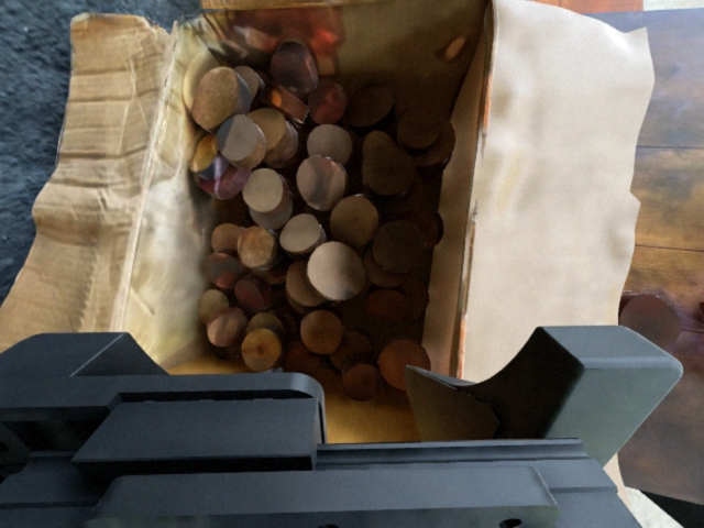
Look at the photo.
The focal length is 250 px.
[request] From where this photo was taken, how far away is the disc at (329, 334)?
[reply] Close to 29.5 cm.
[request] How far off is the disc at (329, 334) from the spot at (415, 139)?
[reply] Straight line: 24.9 cm.
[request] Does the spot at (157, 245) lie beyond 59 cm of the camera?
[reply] no
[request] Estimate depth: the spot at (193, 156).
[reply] 31.5 cm.
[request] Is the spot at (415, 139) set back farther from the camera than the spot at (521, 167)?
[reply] yes
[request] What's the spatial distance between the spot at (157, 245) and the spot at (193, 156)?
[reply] Around 12.0 cm, point to point.
